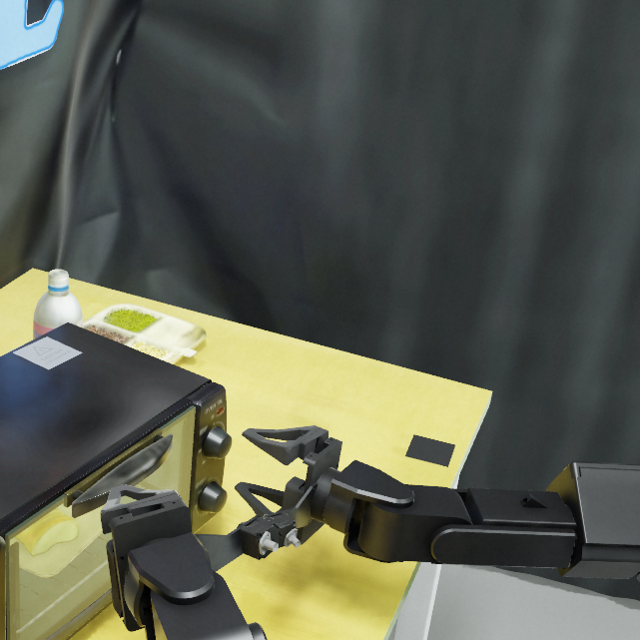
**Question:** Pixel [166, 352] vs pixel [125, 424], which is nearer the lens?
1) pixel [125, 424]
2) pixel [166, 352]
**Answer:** 1

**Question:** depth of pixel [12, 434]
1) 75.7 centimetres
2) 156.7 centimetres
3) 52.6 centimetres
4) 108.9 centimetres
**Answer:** 4

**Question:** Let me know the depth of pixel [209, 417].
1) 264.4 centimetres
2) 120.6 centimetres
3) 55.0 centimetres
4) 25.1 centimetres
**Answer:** 2

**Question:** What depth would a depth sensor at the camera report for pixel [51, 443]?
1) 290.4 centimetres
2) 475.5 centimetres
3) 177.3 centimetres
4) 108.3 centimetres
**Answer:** 4

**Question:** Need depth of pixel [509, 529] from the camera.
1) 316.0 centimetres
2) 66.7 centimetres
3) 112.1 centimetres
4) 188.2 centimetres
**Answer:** 3

